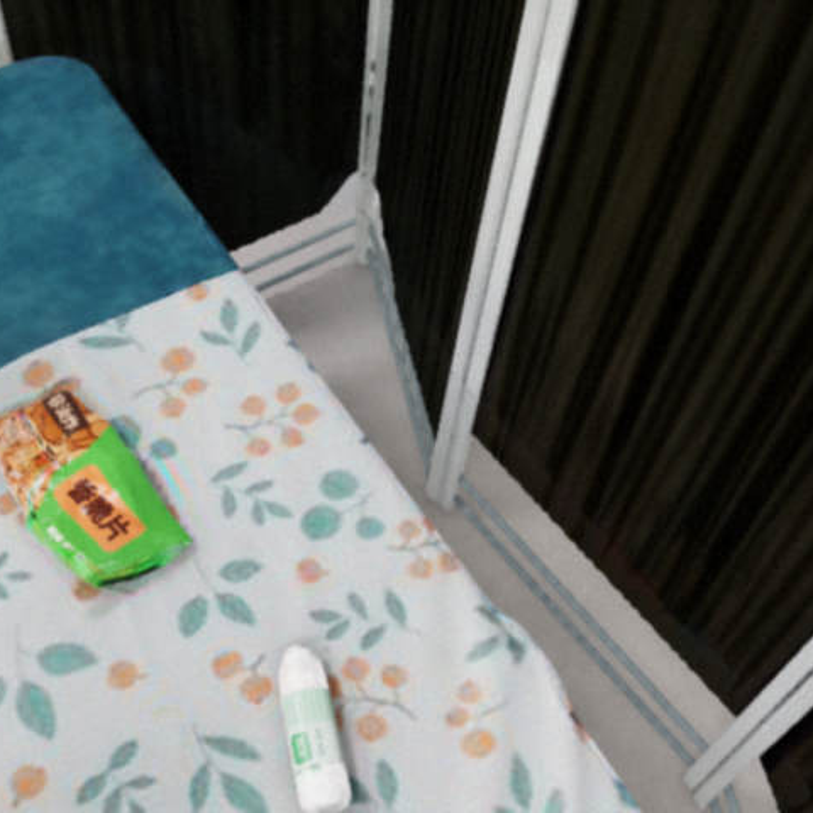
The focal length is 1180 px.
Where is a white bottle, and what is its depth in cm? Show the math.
Position in the image: (312, 725)
Opposite edges: (291, 756), (342, 746)
Apparent span = sqrt((342 - 291)^2 + (756 - 746)^2) = 52 px
True span ≈ 3.7 cm
Depth = focal length * true span / apparent span = 1180 * 3.7 / 52 = 84.0 cm
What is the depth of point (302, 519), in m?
0.982
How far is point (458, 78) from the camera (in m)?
1.320
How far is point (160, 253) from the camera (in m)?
1.136
